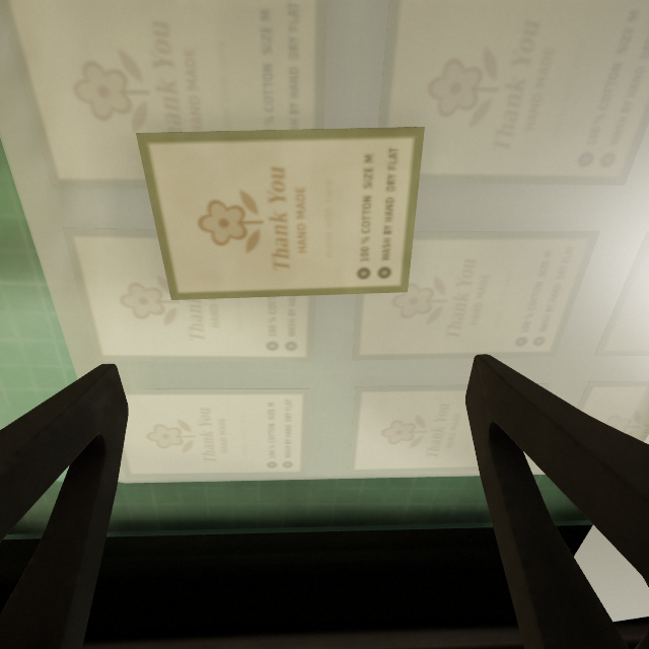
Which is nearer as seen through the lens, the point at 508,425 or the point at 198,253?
the point at 508,425

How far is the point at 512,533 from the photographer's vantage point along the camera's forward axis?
9.8 centimetres

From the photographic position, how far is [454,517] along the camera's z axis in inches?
8.79

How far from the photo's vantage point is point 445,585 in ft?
0.658

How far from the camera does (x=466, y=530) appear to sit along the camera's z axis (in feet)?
0.705

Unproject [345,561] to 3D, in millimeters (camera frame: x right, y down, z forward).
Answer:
(8, 90, 203)

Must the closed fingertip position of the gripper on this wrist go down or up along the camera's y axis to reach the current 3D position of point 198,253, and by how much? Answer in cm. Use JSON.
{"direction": "up", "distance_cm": 3.1}

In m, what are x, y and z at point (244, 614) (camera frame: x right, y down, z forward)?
(-0.029, 0.104, 0.192)

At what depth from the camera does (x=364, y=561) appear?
0.668 feet

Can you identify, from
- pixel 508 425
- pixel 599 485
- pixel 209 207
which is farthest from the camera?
pixel 209 207

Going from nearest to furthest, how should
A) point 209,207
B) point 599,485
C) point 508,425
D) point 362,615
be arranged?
point 599,485 → point 508,425 → point 209,207 → point 362,615

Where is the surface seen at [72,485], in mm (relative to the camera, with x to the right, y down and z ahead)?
(-47, 30, 100)

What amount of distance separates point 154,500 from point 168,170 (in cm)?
13.5

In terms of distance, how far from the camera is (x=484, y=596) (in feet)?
0.653

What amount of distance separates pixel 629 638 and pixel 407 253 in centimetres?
16.9

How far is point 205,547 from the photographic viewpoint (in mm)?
205

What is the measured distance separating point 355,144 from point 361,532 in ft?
0.503

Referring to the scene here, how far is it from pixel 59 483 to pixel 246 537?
0.239 feet

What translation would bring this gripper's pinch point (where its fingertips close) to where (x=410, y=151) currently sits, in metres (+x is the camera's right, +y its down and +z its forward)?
(0.026, -0.053, 0.008)

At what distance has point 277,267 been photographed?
0.141m

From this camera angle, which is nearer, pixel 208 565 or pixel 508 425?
pixel 508 425

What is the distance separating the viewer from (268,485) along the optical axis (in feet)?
0.669

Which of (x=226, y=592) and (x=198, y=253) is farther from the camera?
(x=226, y=592)

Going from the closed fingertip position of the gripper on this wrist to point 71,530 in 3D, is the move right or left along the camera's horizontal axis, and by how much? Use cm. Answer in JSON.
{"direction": "left", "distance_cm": 4.0}

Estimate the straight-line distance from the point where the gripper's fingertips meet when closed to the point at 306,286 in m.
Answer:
0.036

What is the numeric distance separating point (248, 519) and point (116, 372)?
0.417 feet
